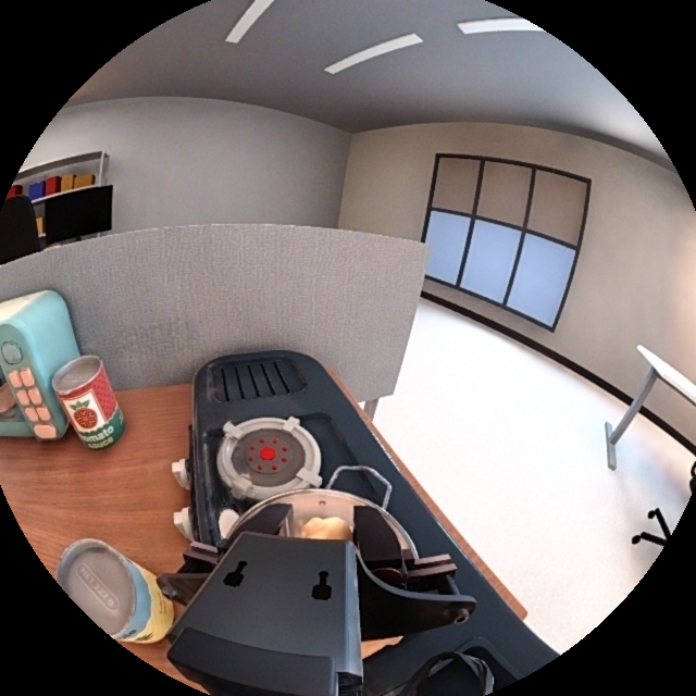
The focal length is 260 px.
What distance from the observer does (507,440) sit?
47.39 inches

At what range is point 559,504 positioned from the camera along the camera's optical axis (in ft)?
2.599

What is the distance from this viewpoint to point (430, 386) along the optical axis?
5.296 feet

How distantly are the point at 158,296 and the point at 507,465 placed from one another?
1.461 metres

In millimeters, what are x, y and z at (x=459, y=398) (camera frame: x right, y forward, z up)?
(717, 1531, -325)

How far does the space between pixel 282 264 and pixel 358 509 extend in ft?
0.900

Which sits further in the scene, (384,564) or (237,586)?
(384,564)

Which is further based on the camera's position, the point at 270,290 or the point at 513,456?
the point at 513,456

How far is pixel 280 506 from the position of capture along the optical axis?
103mm

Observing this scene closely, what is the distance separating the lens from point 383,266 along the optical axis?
0.361 metres

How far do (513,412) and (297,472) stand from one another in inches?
68.87

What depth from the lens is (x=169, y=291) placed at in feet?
0.802

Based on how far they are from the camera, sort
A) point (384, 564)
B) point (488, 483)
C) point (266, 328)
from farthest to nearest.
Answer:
1. point (488, 483)
2. point (266, 328)
3. point (384, 564)

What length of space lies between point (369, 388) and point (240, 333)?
10.15 inches

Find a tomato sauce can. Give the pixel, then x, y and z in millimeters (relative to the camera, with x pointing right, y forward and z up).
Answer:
[91, 386], at (-238, 153, -36)

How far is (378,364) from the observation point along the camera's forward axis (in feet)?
1.491

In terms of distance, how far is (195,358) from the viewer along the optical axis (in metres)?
0.297

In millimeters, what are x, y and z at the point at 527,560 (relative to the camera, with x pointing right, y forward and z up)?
(698, 576, -825)
